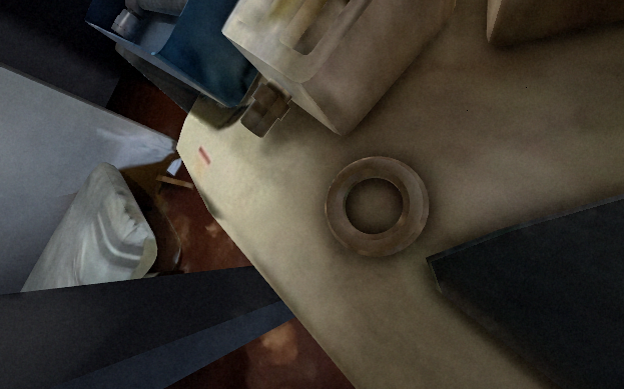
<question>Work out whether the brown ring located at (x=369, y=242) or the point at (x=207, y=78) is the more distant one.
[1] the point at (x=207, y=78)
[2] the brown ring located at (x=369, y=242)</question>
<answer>1</answer>
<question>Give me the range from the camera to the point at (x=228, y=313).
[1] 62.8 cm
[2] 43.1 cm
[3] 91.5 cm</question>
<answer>2</answer>
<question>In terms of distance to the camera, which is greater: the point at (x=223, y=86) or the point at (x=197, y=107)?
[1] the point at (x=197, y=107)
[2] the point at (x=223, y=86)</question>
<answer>1</answer>
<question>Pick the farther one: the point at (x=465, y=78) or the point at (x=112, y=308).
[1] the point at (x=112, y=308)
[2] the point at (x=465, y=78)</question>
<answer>1</answer>
